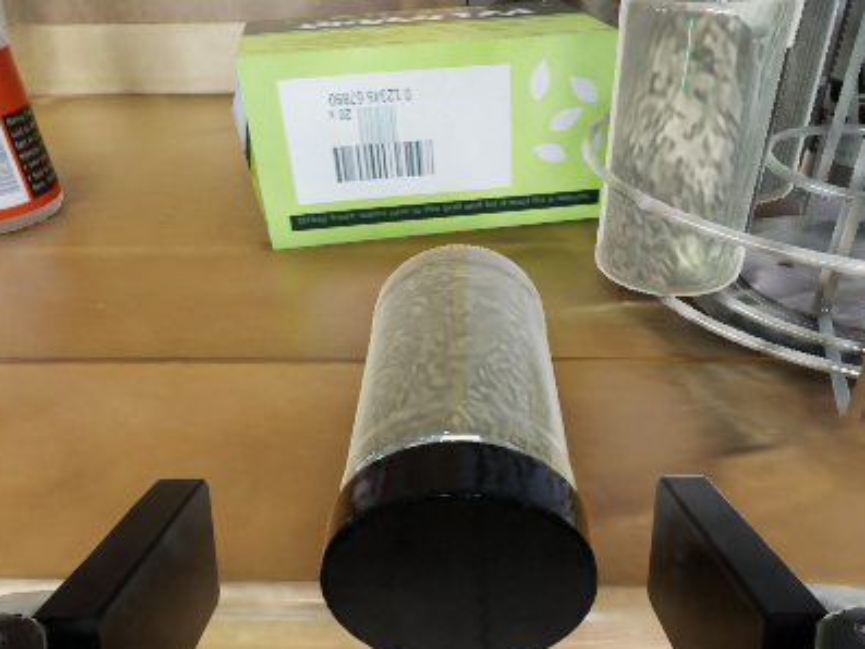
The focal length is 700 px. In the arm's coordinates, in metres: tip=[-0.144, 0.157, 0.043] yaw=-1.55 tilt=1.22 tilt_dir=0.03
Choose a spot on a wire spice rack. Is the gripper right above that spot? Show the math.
Wire spice rack: pixel (787, 303)
Going straight down, the gripper lands at: (437, 620)
Gap right in the image: about 0.105 m
Gap up in the image: about 0.106 m
Image right, in the arm's axes = (cos(yaw), sin(yaw)) = (cos(-1.55), sin(-1.55)) = (0.021, -1.000)
Image up, in the arm's axes = (-sin(yaw), cos(yaw)) = (1.000, 0.021)
Move = gap right * image right + gap up * image up = 0.105 * (0.021, -1.000) + 0.106 * (1.000, 0.021) = (0.108, -0.103) m
Goal = tip + move = (-0.144, 0.157) + (0.108, -0.103) = (-0.036, 0.054) m
Length of the move = sqrt(0.108^2 + (-0.103)^2) = 0.149 m
Lined up (within 0.02 m)? 0.149 >= 0.02, so no
